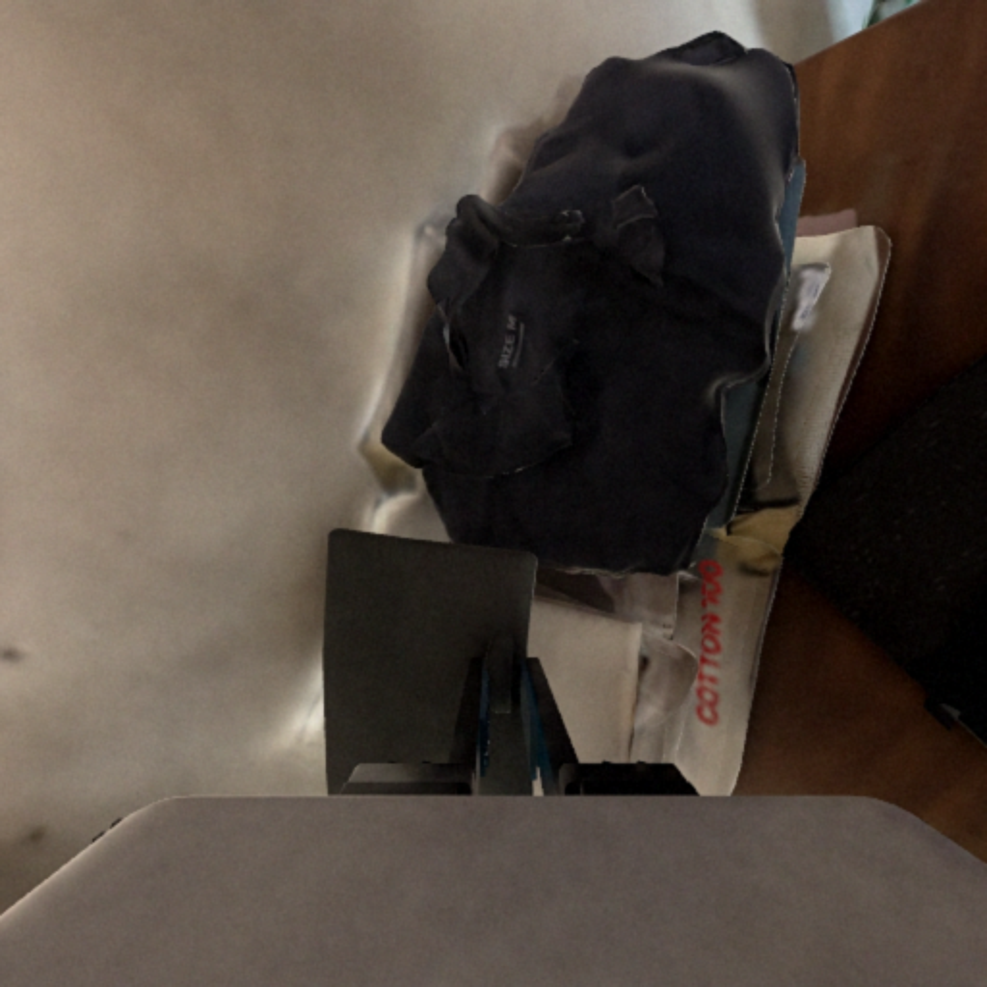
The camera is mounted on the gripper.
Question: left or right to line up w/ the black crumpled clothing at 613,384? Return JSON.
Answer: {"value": "right"}

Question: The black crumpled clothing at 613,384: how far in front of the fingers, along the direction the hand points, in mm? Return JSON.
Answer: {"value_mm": 23}

